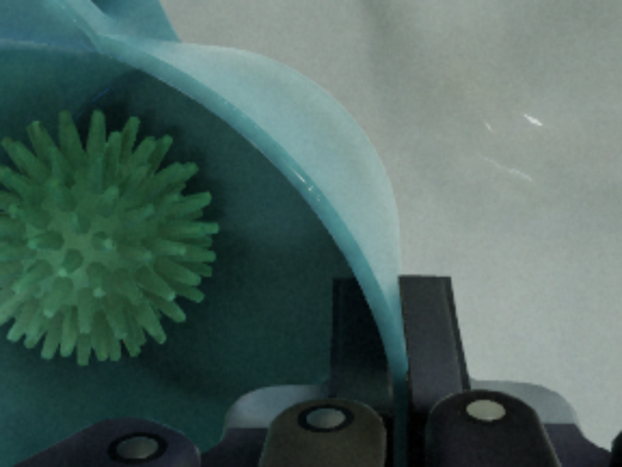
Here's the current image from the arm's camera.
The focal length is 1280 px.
Query: For this image, determine the depth of the green spiky ball at x=104, y=245.
A) 30.8 cm B) 18.5 cm C) 11.2 cm
Result: B
Query: What's the camera's distance to the point at x=91, y=431?
A) 13.0 cm B) 26.4 cm C) 3.1 cm D) 6.4 cm
Result: A
Query: In the actual world, the point at x=541, y=390 is how far from the green spiky ball at x=104, y=245?
A) 7.0 cm B) 10.6 cm
Result: A
Query: the depth at the point at x=156, y=18?
A) 17.3 cm B) 28.8 cm C) 10.3 cm D) 48.1 cm
Result: A
Query: Could you work out the distance between the point at x=74, y=3 and the point at x=249, y=414?
A) 9.3 cm B) 17.3 cm C) 5.0 cm
Result: C
Query: Estimate the distance from the camera to the point at x=571, y=416.
A) 6.8 cm B) 14.1 cm C) 3.3 cm
Result: B
Query: Determine whether the point at x=74, y=3 is positioned at a distance of less than 8 cm from the camera.
A) Yes B) No
Result: B
